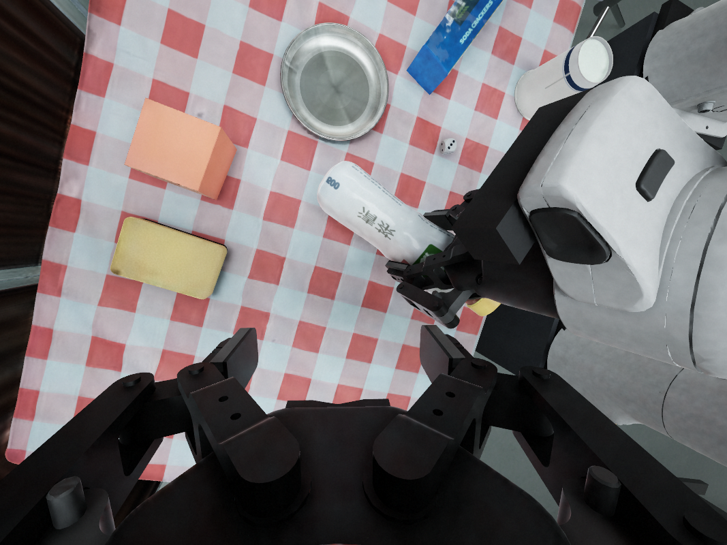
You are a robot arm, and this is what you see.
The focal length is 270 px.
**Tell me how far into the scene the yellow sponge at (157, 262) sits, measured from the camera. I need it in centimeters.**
30.0cm

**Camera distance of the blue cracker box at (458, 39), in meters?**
0.347m

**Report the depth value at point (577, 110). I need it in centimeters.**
12.1cm

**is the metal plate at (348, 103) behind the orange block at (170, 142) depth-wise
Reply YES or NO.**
YES

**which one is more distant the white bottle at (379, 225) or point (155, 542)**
the white bottle at (379, 225)

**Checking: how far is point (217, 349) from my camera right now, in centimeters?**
11.9cm

